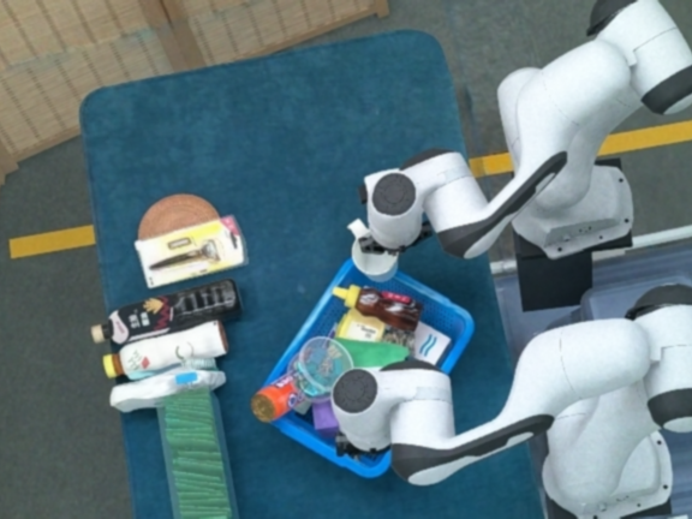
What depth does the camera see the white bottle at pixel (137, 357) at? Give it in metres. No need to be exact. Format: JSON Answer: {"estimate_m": 3.7}
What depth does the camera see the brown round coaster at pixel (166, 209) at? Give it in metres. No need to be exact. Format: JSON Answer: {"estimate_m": 3.9}
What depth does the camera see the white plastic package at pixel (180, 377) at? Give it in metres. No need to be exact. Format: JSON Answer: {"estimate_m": 3.6}
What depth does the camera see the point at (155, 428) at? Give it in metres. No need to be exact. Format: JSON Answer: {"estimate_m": 3.7}
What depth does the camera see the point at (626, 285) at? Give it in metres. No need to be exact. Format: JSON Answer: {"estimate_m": 3.7}
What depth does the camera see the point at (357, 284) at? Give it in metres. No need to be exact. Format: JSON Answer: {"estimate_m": 3.7}
